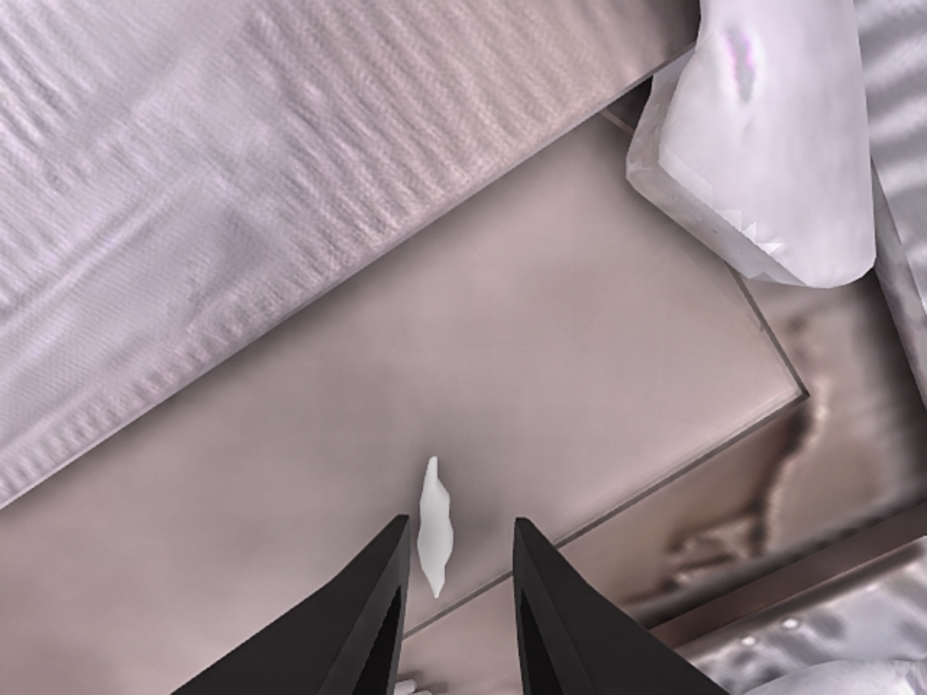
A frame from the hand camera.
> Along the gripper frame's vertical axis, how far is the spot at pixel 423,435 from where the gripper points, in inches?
up 0.9 inches
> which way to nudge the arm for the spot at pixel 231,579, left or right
left
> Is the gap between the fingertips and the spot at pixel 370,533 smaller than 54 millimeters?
yes
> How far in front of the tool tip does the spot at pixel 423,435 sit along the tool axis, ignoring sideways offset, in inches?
about 0.4 inches
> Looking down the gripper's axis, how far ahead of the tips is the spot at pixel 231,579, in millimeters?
about 10 millimeters
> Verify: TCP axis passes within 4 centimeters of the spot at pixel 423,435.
yes
